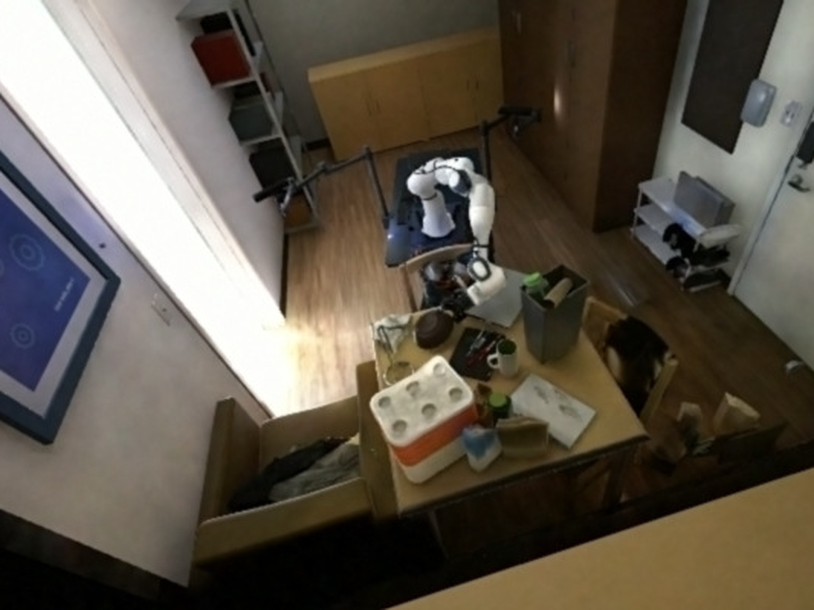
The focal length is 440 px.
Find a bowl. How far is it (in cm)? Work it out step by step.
Pixel: (432, 334)
Edges: (417, 344), (448, 313)
Size in the image = sqrt((448 - 417)**2 + (344 - 313)**2) = 44 px
True size ~ 19.4 cm
Depth = focal length * true size / size in the image = 440 * 19.4 / 44 = 194.0 cm
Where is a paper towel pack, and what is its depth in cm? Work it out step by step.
Pixel: (431, 427)
Edges: (388, 445), (471, 391)
Size in the image = sqrt((471 - 388)**2 + (445 - 391)**2) = 99 px
True size ~ 30.7 cm
Depth = focal length * true size / size in the image = 440 * 30.7 / 99 = 136.4 cm
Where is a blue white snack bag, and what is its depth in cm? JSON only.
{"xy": [481, 439], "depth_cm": 137.8}
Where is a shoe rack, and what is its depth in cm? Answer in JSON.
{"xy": [660, 201], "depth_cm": 301.1}
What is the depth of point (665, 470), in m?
2.165
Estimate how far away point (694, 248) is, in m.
2.826
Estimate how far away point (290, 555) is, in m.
1.489
